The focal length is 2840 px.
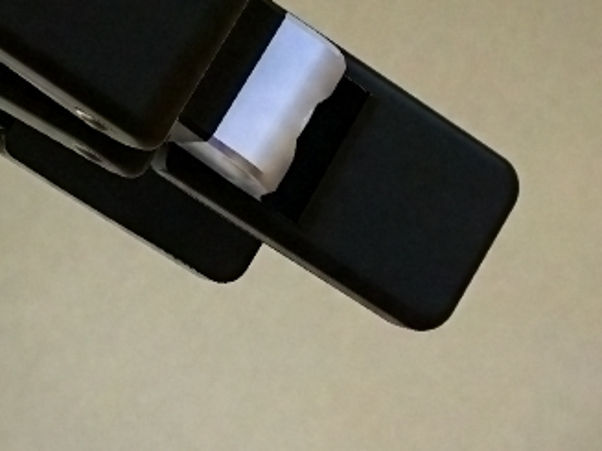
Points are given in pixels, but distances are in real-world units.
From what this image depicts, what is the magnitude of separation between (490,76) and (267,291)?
122 mm

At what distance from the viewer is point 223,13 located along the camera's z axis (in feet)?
0.912

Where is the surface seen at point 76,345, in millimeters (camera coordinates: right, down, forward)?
(-88, 47, 1120)

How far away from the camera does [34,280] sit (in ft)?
3.667

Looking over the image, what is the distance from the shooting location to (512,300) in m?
1.126

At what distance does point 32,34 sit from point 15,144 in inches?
4.10

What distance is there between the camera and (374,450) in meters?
1.128

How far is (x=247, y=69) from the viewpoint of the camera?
29.3 centimetres

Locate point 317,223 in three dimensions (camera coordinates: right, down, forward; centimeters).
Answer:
(0.2, 0.0, 30.9)

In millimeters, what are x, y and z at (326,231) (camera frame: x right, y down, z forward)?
(3, 1, 310)

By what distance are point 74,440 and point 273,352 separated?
0.086 metres

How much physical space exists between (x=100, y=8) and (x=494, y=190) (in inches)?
2.45

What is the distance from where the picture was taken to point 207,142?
0.293 meters

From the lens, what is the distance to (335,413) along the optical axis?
44.33 inches

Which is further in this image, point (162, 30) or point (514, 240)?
point (514, 240)

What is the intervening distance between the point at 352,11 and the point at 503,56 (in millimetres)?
62

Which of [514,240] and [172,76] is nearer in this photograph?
[172,76]

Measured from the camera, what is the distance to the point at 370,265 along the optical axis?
1.023 feet

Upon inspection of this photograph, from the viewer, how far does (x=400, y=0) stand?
43.96 inches
